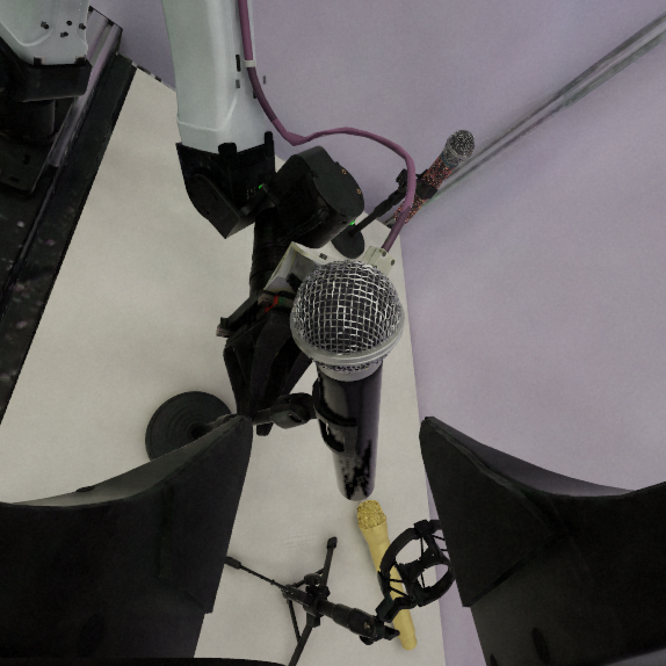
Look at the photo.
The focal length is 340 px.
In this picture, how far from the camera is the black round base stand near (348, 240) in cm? 79.7 cm
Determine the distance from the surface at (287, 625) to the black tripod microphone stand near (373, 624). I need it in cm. 19.1 cm
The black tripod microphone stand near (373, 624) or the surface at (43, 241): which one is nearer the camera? the black tripod microphone stand near (373, 624)
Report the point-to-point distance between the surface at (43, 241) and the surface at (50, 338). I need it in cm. 13.5 cm
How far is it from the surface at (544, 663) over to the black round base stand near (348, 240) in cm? 78.7 cm
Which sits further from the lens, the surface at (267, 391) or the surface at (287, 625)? the surface at (287, 625)
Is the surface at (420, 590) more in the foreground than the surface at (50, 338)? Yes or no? yes
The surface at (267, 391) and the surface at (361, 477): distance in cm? 11.6 cm
